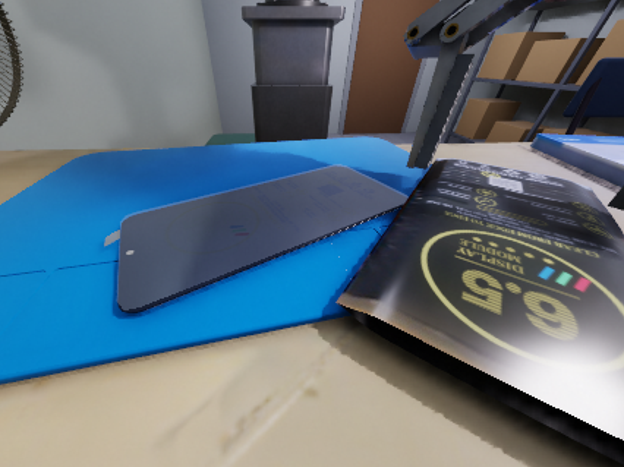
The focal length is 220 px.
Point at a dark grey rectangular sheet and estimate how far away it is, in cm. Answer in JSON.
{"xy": [205, 240], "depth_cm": 9.9}
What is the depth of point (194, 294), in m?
0.08
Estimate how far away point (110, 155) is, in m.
0.20
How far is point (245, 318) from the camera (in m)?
0.07
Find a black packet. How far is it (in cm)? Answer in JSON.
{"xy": [526, 331], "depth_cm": 6.1}
